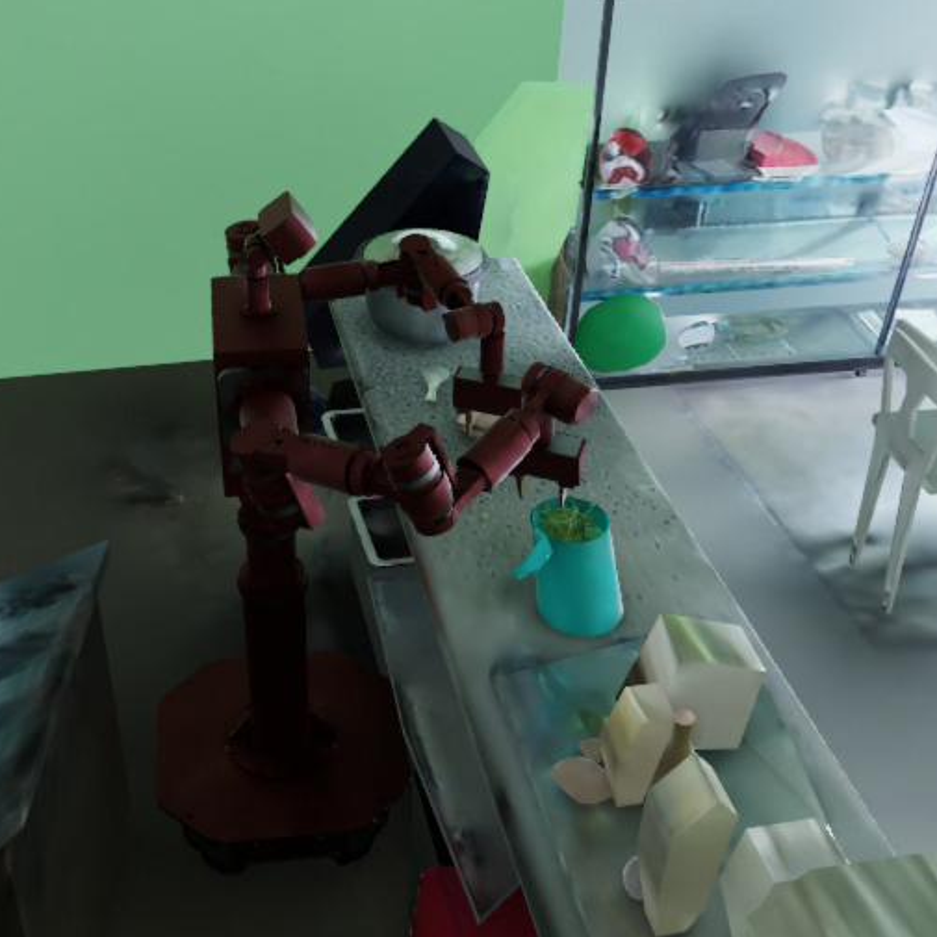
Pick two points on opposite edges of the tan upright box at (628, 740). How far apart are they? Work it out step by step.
True span: about 9.1 cm
Endpoints: (601, 730), (662, 754)
Apparent span = sqrt((662 - 601)^2 + (754 - 730)^2) = 66 px
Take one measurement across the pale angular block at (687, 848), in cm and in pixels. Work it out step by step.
True span: about 10.6 cm
Endpoints: (640, 831), (721, 861)
Apparent span = sqrt((721 - 640)^2 + (861 - 831)^2) = 86 px
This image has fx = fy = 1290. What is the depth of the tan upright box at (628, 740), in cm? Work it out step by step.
Depth = focal length * true span / apparent span = 1290 * 9.1 / 66 = 177.9 cm
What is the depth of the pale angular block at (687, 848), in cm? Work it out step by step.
Depth = focal length * true span / apparent span = 1290 * 10.6 / 86 = 159.0 cm
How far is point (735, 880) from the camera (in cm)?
156.2
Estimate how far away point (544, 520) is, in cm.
225.5
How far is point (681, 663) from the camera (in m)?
1.818
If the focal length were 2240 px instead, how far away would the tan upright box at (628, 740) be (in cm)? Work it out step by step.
Depth = focal length * true span / apparent span = 2240 * 9.1 / 66 = 308.8 cm
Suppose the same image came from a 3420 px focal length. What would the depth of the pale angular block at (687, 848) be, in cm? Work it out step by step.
Depth = focal length * true span / apparent span = 3420 * 10.6 / 86 = 421.5 cm
